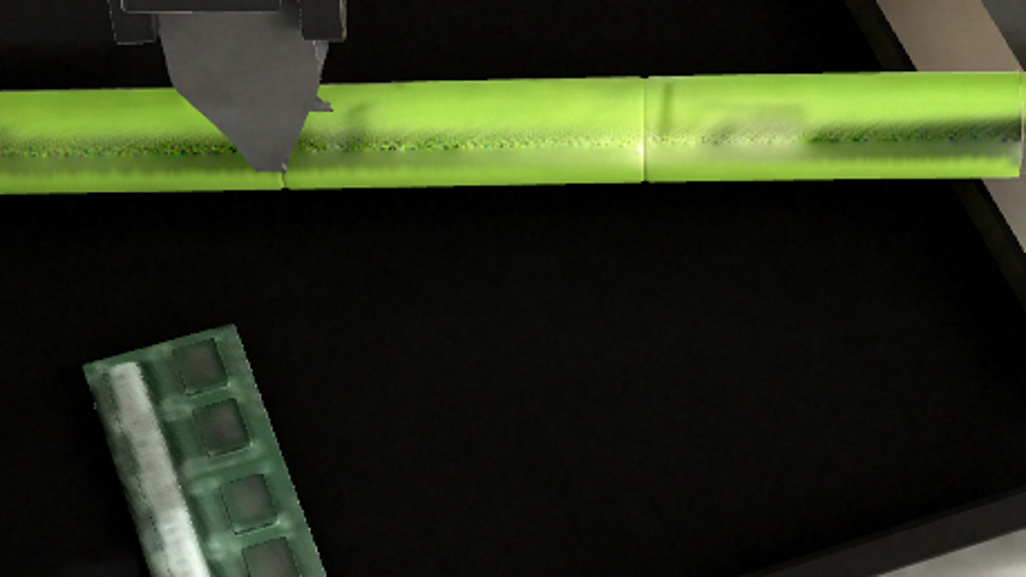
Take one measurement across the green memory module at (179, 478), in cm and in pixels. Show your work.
Real size ≈ 2.8 cm
Edges: (125, 497), (279, 445)
Size in pixels = √((279 - 125)² + (497 - 445)²) = 163 px
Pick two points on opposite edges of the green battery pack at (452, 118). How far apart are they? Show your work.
Real size ≈ 1.9 cm
Edges: (452, 80), (454, 185)
Size in pixels = √((454 - 452)² + (185 - 80)²) = 105 px
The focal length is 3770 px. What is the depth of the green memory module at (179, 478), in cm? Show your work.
Distance from the camera = focal length × real size / size in pixels = 3770 × 2.8 / 163 = 64.8 cm
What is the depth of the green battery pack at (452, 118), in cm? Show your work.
Distance from the camera = focal length × real size / size in pixels = 3770 × 1.9 / 105 = 68.2 cm
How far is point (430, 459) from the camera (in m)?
0.661
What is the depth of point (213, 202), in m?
0.706
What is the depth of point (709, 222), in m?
0.695
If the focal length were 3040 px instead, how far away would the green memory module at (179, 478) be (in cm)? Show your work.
Distance from the camera = focal length × real size / size in pixels = 3040 × 2.8 / 163 = 52.2 cm
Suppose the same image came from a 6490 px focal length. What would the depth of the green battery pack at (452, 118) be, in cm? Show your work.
Distance from the camera = focal length × real size / size in pixels = 6490 × 1.9 / 105 = 117.4 cm
